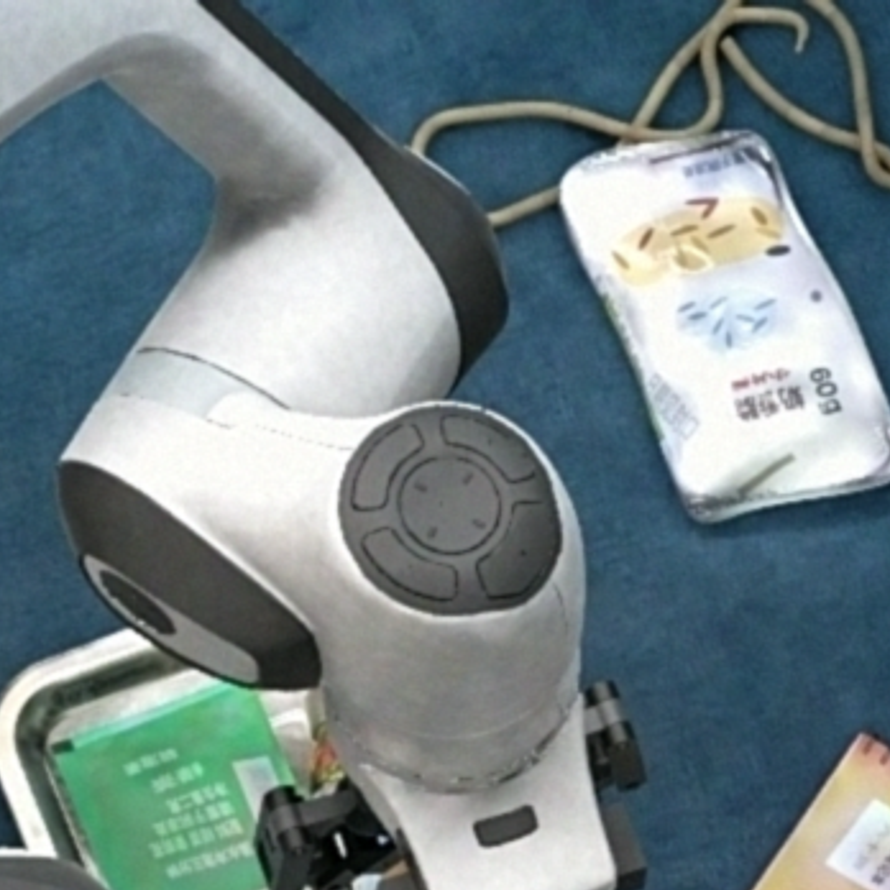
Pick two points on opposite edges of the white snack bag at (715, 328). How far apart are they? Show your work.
Real span ≈ 9.2 cm
Endpoints: (632, 364), (833, 278)
Span in the image = √((833 - 632)² + (364 - 278)²) = 219 px
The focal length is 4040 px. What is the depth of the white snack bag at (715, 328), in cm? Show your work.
Depth = focal length × real span / span in the image = 4040 × 9.2 / 219 = 169.7 cm
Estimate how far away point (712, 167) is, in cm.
174.1
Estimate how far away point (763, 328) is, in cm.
168.8
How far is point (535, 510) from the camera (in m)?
1.254
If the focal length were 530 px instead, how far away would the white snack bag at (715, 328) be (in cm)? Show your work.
Depth = focal length × real span / span in the image = 530 × 9.2 / 219 = 22.3 cm
